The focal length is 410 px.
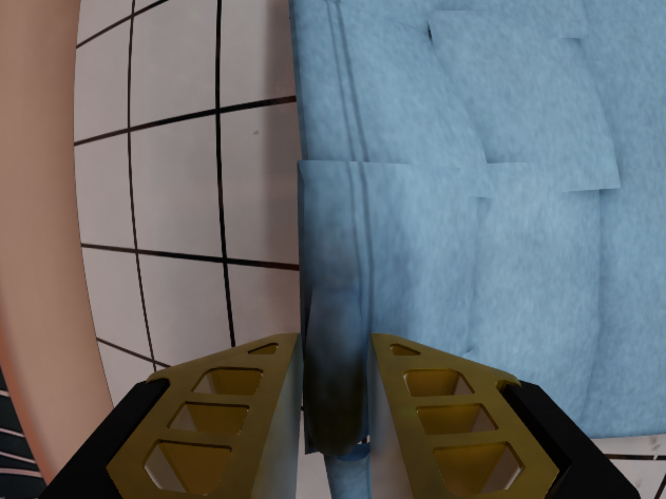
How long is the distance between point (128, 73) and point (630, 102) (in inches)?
13.51

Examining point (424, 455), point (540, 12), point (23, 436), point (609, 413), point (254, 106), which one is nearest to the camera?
point (424, 455)

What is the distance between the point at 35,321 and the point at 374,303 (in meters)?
0.372

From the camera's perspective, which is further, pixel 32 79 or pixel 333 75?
pixel 32 79

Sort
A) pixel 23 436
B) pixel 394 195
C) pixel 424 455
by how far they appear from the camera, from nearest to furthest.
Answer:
pixel 424 455
pixel 394 195
pixel 23 436

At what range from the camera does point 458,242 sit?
13.6 cm

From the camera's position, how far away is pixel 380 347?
81mm

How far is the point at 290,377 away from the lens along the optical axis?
0.247 feet

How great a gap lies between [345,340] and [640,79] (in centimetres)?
17.4

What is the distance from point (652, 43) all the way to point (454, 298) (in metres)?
0.151

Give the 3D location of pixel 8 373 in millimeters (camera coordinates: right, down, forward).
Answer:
(-304, 117, 289)

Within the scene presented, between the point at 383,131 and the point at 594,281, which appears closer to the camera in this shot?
the point at 383,131

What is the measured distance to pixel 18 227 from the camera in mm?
303

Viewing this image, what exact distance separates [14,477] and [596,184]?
513 mm

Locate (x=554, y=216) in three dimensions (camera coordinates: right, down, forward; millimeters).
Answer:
(90, -13, 150)

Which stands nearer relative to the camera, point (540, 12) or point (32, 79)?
point (540, 12)

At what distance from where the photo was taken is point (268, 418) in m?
0.055

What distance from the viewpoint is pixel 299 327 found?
25.4cm

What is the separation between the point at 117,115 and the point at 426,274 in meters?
0.297

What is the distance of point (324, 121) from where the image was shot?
0.117m

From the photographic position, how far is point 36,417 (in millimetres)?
311

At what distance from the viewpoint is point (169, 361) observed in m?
0.322

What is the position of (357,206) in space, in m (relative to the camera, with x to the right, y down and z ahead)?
(0.006, -0.011, 0.106)
